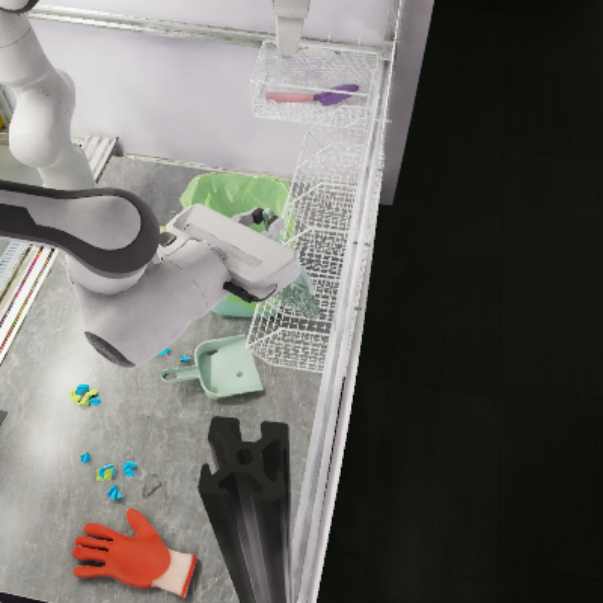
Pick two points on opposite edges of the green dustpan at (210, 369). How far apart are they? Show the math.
True size ~ 20.0 cm
Endpoints: (161, 379), (253, 361)
Apparent size = sqrt((253 - 161)**2 + (379 - 361)**2) = 94 px
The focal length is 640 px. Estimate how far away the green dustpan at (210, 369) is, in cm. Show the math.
Depth = focal length * true size / apparent size = 640 * 20.0 / 94 = 136.2 cm
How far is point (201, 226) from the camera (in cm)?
87.8
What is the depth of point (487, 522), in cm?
193.9
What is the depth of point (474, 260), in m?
2.524
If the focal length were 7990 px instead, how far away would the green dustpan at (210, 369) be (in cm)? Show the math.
Depth = focal length * true size / apparent size = 7990 * 20.0 / 94 = 1700.0 cm
